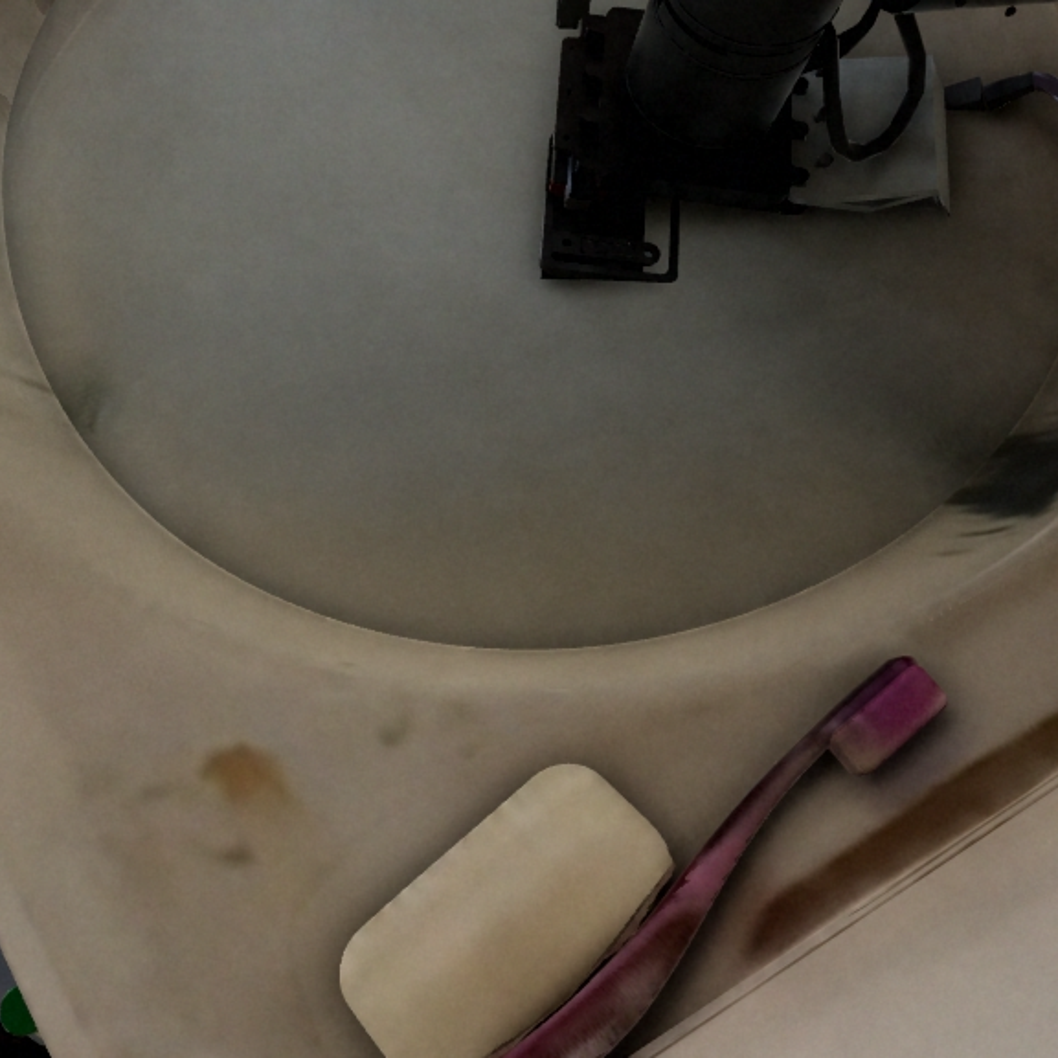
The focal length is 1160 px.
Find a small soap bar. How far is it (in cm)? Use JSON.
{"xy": [465, 911], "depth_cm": 27.6}
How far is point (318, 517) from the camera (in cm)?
40.2
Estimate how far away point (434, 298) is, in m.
0.425
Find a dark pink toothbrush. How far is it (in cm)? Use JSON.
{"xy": [603, 1003], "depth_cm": 25.2}
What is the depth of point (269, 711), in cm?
31.0
